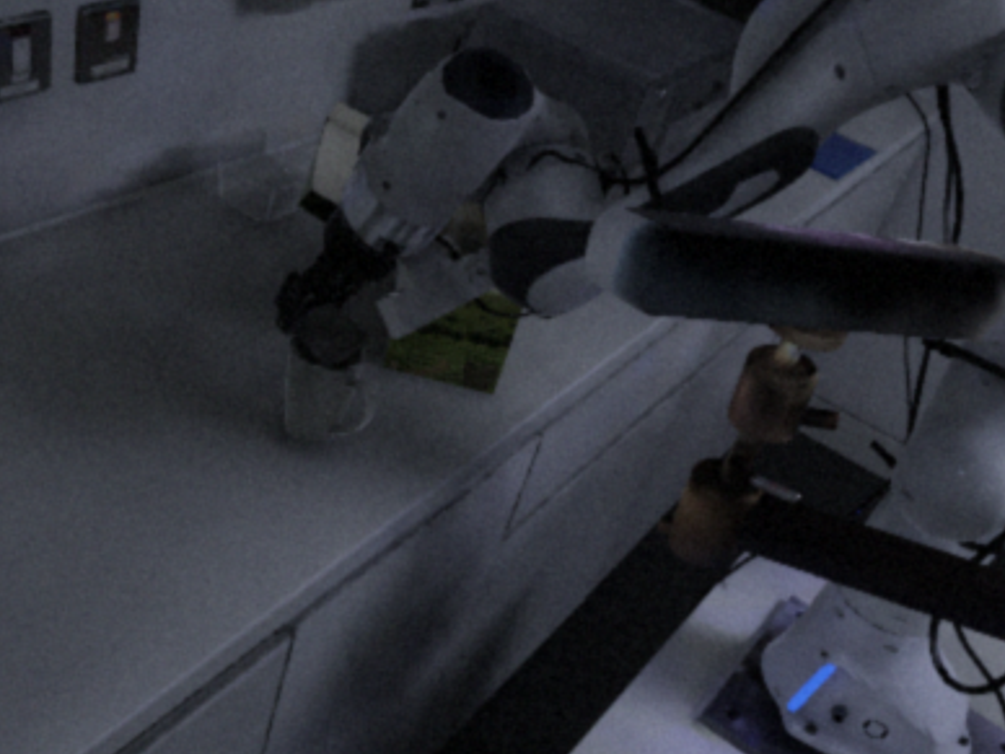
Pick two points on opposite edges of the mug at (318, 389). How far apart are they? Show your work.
Actual size ≈ 8.9 cm
Edges: (285, 389), (374, 389)
Size in the image = 374 - 285 = 89 px
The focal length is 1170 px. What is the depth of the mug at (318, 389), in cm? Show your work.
Depth = focal length * actual size / size in the image = 1170 * 8.9 / 89 = 117.0 cm
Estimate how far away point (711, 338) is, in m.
1.89
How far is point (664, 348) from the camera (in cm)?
165.1
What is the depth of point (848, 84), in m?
0.84
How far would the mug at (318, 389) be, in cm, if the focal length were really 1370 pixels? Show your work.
Depth = focal length * actual size / size in the image = 1370 * 8.9 / 89 = 137.0 cm
